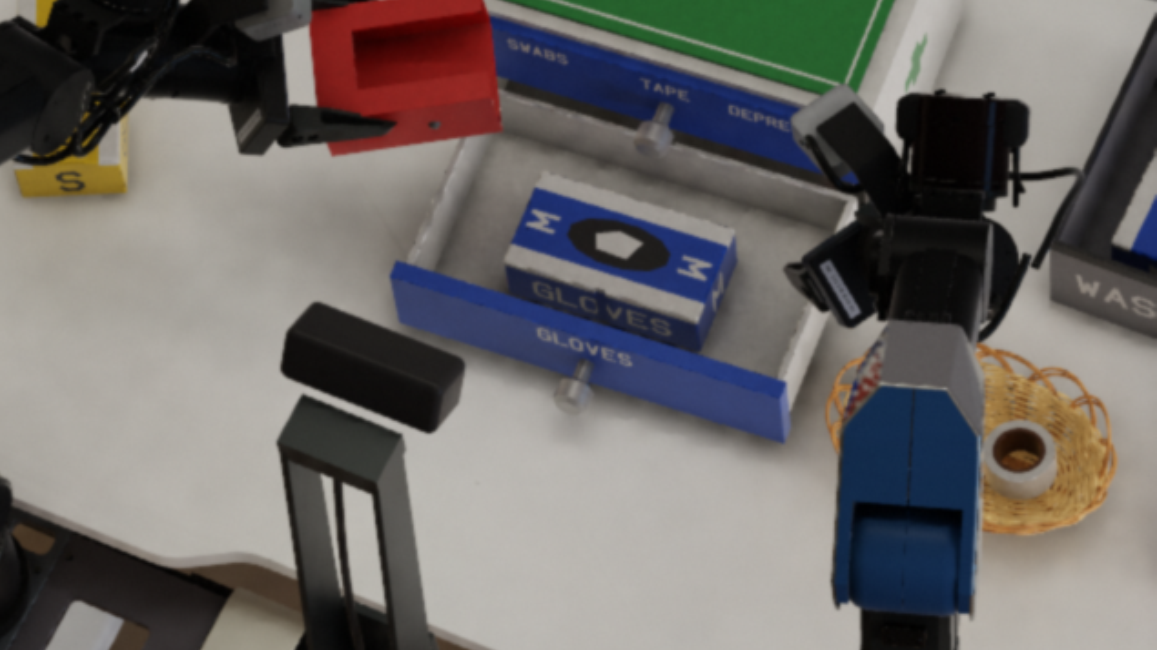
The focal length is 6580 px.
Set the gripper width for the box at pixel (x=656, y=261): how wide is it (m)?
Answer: 0.08 meters.
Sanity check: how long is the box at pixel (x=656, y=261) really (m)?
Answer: 0.13 meters.
